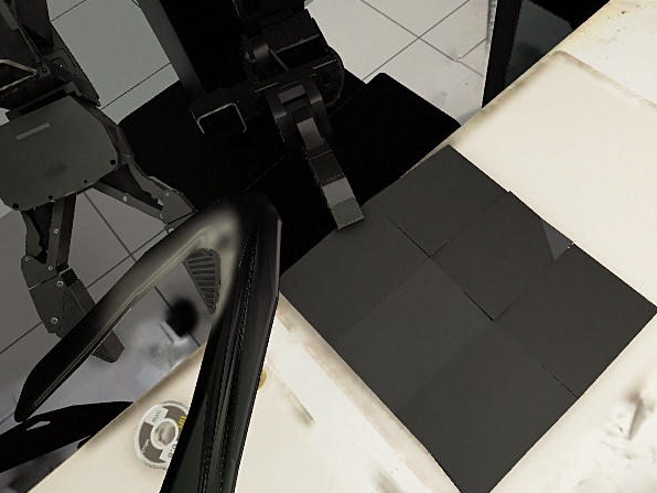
- How far into the scene is the black work mat near (x=428, y=339), counting from the camera?
[A] 0.741 metres
[B] 0.458 metres
- B
- Which sits in front relative to the camera, the surface at (x=536, y=331) or the surface at (x=225, y=60)?
[A] the surface at (x=536, y=331)
[B] the surface at (x=225, y=60)
- A
- Looking at this photo, what's the depth of the surface at (x=462, y=397)?
[A] 0.261 metres
[B] 0.437 metres
- B
